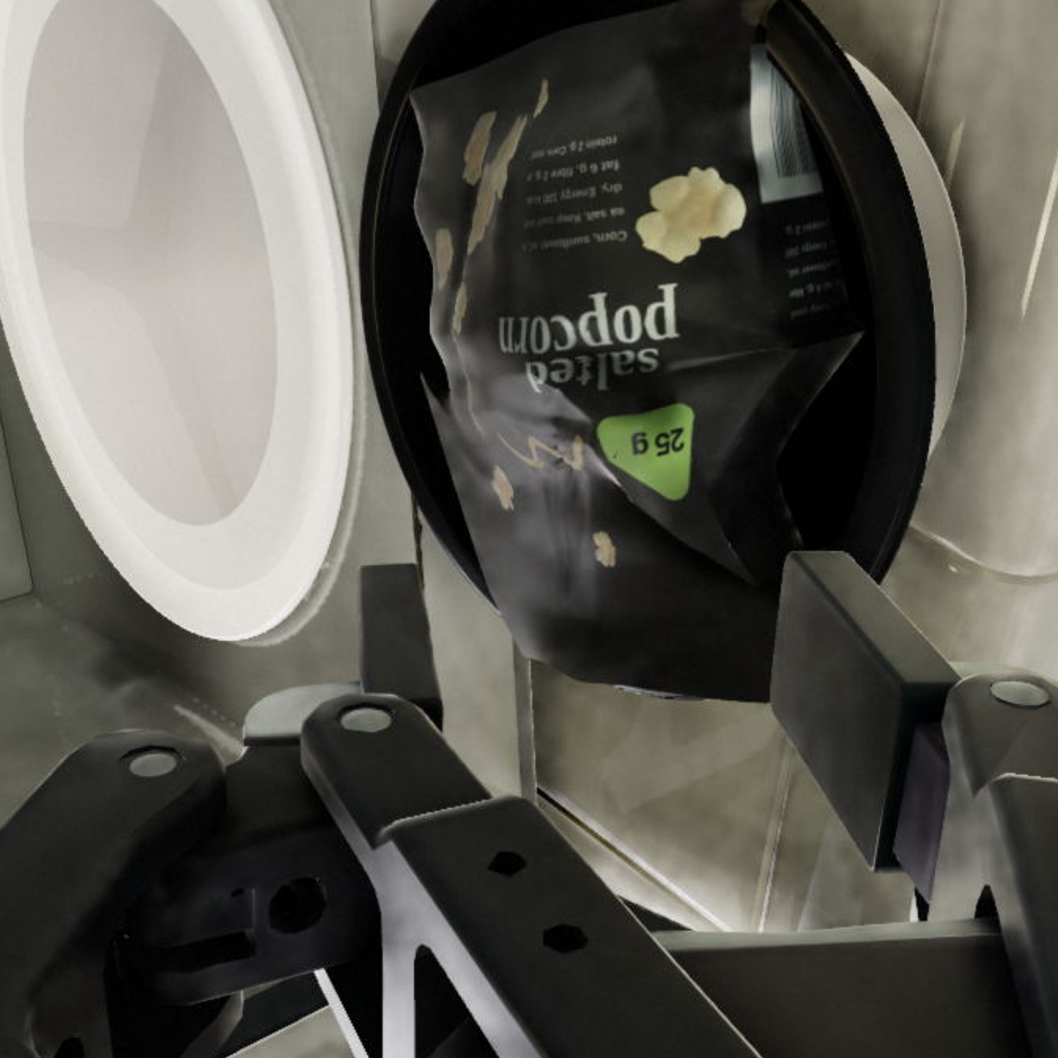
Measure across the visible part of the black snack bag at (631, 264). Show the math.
True span ≈ 13.7 cm
Edges: (598, 20), (689, 695)
Span in pixels = sqrt((689 - 598)^2 + (695 - 20)^2) = 681 px
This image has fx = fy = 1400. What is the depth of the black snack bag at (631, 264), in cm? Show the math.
Distance from the camera = focal length * true span / span in pixels = 1400 * 13.7 / 681 = 28.2 cm
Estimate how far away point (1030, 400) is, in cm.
29.3
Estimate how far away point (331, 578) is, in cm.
46.3
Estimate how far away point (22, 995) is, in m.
0.09
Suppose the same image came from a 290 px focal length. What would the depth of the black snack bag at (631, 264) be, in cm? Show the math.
Distance from the camera = focal length * true span / span in pixels = 290 * 13.7 / 681 = 5.8 cm
